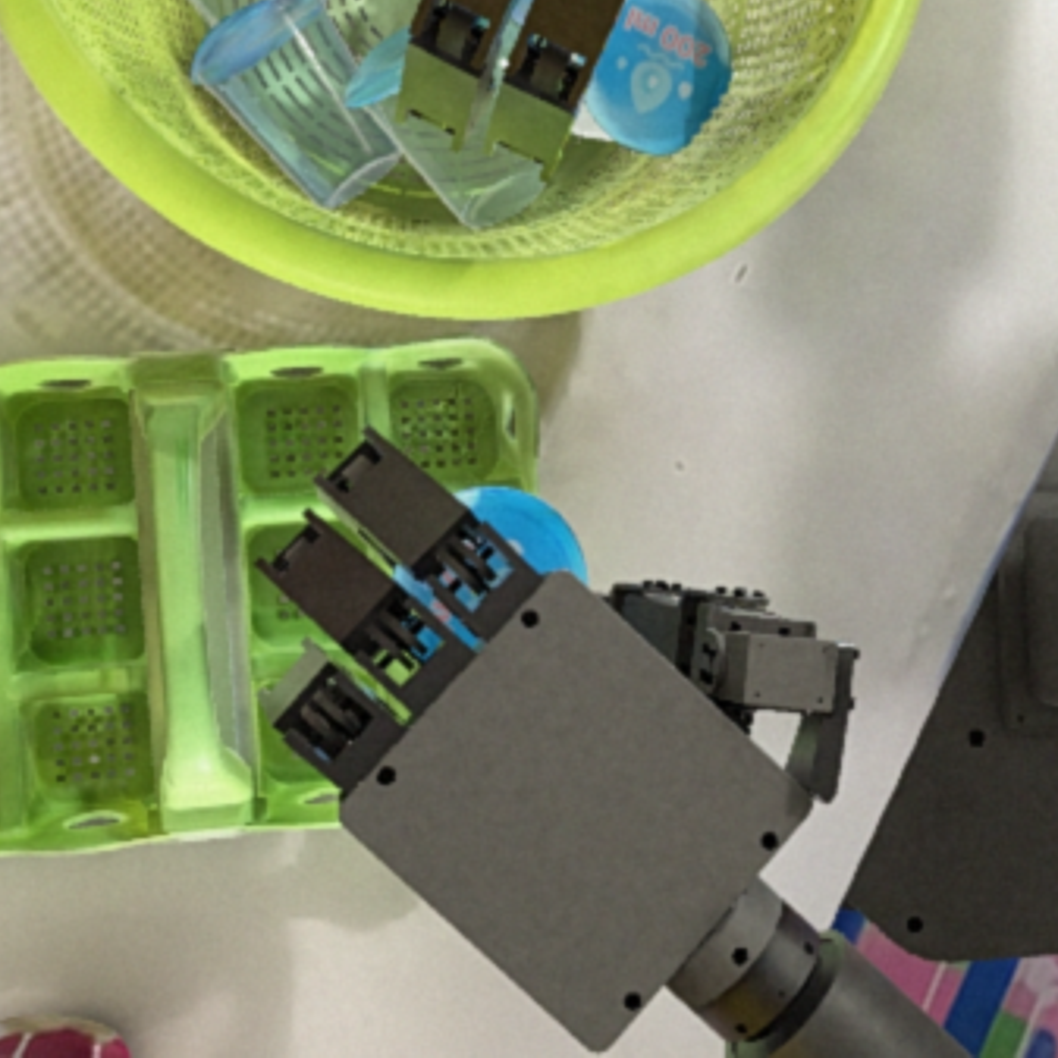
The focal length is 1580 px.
The image puts the blue lidded water cup located at (271, 86) at a depth of 26.0 inches.
The breadth of the blue lidded water cup located at (271, 86) is about 2.1 inches.
